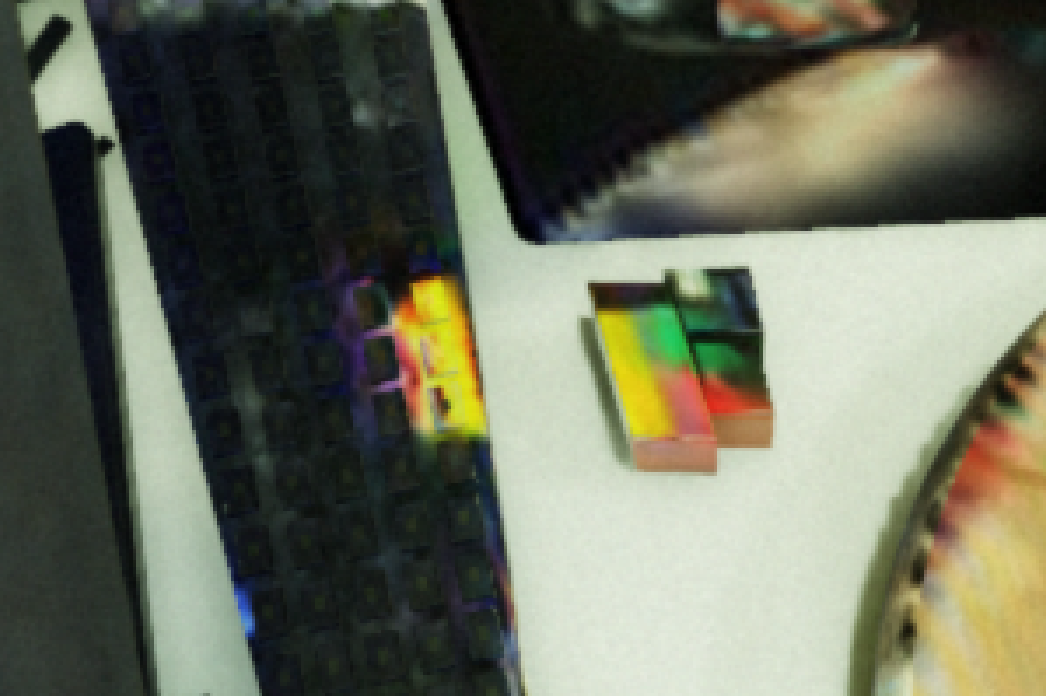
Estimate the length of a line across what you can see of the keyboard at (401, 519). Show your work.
Physical span ~ 8.6 cm
Opposite edges: (224, 545), (499, 505)
Span in pixels = sqrt((499 - 224)**2 + (545 - 505)**2) = 278 px
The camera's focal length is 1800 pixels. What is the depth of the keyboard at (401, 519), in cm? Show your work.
Depth = focal length * physical span / span in pixels = 1800 * 8.6 / 278 = 55.7 cm
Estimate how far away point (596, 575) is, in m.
0.561
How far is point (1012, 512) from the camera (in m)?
0.489
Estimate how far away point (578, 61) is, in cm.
63.6
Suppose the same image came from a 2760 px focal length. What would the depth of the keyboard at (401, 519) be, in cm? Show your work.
Depth = focal length * physical span / span in pixels = 2760 * 8.6 / 278 = 85.4 cm
